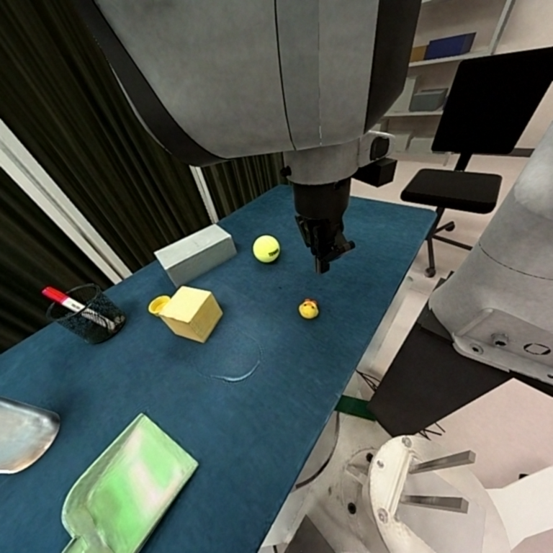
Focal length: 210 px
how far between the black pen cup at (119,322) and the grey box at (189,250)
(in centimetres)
22.2
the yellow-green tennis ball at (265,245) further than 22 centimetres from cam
yes
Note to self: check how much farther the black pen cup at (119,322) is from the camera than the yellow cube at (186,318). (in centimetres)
10.6
